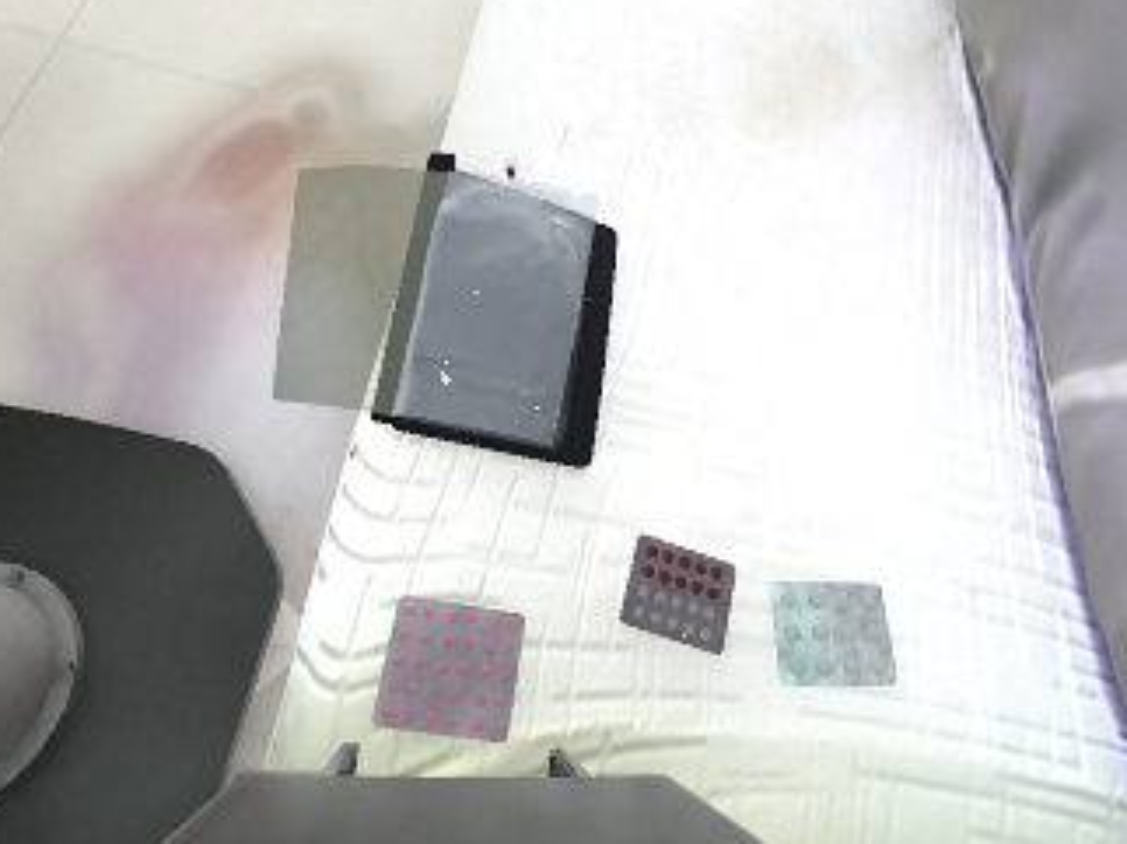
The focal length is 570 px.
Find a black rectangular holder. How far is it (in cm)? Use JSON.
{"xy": [484, 267], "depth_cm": 31.5}
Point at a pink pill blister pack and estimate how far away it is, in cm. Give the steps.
Pixel: (449, 660)
Opposite edges: (385, 659), (517, 679)
Apparent size = √((517 - 385)² + (679 - 659)²) = 134 px
Physical size ≈ 6.9 cm
Depth = focal length × physical size / apparent size = 570 × 6.9 / 134 = 29.4 cm
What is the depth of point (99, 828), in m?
0.504
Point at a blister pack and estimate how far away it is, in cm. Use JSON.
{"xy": [831, 614], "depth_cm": 34.4}
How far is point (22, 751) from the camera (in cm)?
50.2
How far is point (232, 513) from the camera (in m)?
0.603
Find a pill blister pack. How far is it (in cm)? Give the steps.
Pixel: (705, 583)
Opposite edges: (630, 577), (731, 611)
Apparent size = √((731 - 630)² + (611 - 577)²) = 107 px
Physical size ≈ 6.4 cm
Depth = focal length × physical size / apparent size = 570 × 6.4 / 107 = 34.1 cm
